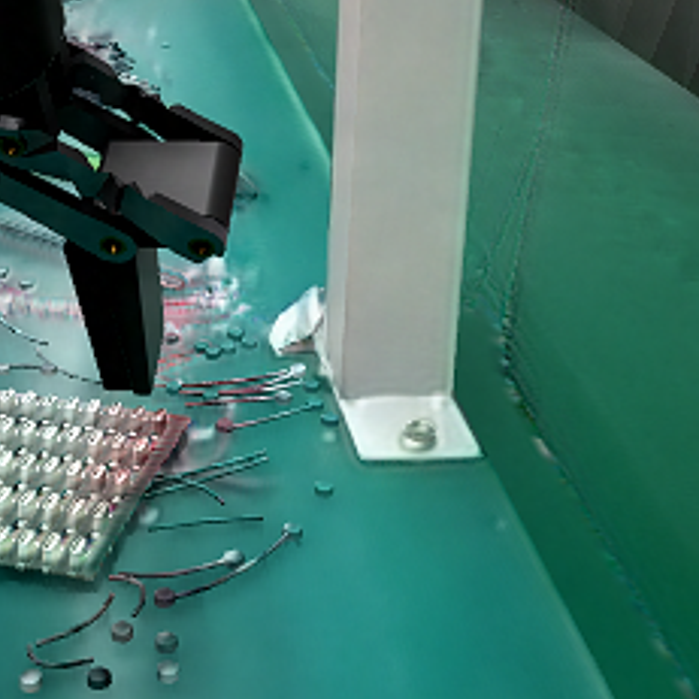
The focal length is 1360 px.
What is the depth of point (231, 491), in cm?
41.7
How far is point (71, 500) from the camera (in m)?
0.40
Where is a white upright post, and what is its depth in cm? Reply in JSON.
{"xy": [385, 273], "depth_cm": 44.7}
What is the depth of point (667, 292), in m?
0.94
